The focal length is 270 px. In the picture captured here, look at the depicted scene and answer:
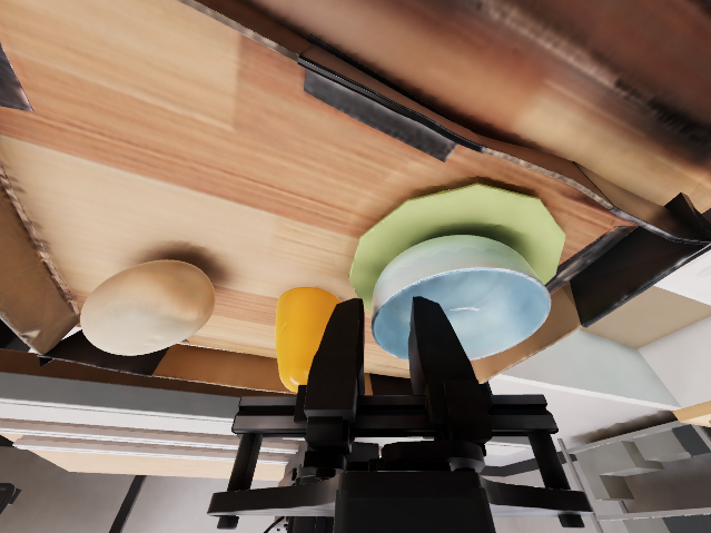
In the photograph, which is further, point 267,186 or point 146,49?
point 267,186

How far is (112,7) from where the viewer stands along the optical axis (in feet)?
0.225

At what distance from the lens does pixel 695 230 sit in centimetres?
9.5

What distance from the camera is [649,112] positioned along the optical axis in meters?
0.082

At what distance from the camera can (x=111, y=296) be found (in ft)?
0.369

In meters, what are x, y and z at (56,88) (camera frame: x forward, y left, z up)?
(0.083, 0.090, 0.055)

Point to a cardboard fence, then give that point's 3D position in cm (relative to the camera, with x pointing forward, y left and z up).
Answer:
(680, 232), at (9.3, -11.8, 1.3)

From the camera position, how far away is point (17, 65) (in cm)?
7.9

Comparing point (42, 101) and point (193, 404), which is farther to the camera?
point (193, 404)

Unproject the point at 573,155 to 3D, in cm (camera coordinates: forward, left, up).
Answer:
(9.3, -8.0, 4.1)

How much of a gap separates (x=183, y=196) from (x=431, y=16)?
0.106 m

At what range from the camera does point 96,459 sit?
518mm

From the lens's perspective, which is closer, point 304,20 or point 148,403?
point 304,20

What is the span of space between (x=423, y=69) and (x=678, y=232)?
0.108 m

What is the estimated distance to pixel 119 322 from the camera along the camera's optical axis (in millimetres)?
112

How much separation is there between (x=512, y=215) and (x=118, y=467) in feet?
2.640

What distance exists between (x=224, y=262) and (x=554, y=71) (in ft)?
0.490

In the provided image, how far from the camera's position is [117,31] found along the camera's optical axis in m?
0.072

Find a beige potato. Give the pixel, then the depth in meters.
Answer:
(163,299), 0.113 meters
